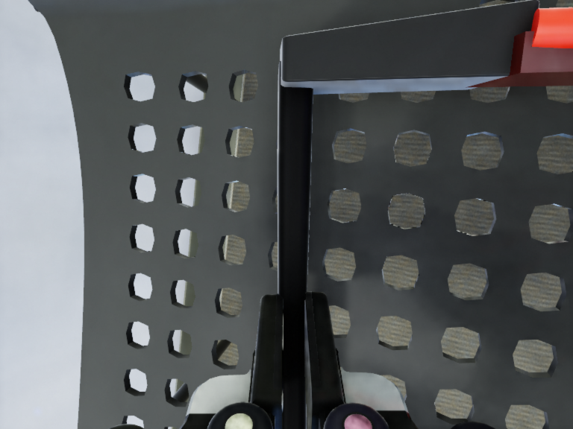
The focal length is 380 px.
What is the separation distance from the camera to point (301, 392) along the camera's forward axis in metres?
0.106

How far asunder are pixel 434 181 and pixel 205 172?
0.090 meters

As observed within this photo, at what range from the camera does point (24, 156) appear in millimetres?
290

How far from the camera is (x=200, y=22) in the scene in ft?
0.515

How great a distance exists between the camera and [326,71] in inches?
3.32

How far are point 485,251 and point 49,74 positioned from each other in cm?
33.2

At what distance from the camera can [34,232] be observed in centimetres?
30.7

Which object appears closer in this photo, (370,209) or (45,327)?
(370,209)

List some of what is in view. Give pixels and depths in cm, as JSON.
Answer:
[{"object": "clamp", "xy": [325, 62], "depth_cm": 8.4}]

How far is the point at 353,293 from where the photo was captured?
0.465 ft

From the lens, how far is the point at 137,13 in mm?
165

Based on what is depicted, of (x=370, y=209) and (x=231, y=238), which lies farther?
(x=231, y=238)

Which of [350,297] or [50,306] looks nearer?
[350,297]

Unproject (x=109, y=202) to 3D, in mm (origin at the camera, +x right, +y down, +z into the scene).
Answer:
(-80, -5, 172)

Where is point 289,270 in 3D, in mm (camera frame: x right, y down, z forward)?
(1, 15, 104)

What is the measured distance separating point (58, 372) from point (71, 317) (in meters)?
0.050

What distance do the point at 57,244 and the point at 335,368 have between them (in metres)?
0.325

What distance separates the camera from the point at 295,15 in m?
0.145
